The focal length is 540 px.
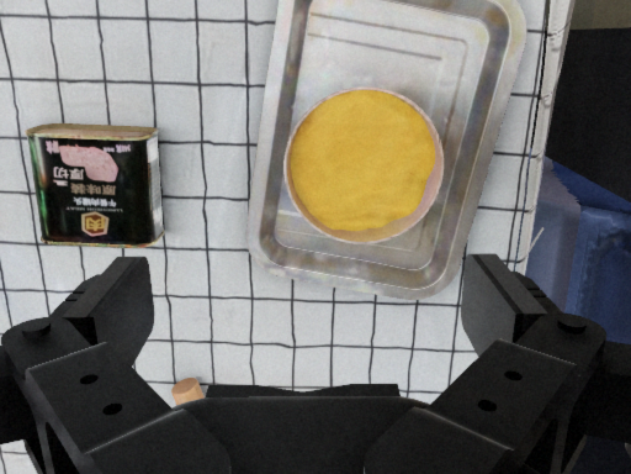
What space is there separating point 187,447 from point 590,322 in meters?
0.08

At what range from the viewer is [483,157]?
1.397 feet

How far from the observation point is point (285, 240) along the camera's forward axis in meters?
0.47

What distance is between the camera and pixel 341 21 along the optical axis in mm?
407

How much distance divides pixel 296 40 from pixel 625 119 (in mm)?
295

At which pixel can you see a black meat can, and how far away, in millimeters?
(73, 195), 414 millimeters

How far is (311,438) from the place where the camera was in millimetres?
75

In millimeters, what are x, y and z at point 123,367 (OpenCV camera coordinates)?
(-29, 20, 81)

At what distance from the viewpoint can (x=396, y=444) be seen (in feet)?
0.20

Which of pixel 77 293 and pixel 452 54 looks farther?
pixel 452 54

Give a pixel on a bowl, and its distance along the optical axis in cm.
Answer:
(434, 178), 40.3 cm

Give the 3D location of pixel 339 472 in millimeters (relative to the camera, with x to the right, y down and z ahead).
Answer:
(3, 30, 69)

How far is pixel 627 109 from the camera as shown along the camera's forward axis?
0.47 m

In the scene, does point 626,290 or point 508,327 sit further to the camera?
point 626,290

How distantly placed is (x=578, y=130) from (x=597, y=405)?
52.8 centimetres

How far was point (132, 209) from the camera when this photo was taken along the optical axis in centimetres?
41.6

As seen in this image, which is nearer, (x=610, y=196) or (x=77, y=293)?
(x=77, y=293)

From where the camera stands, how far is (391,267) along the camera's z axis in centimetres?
47.6
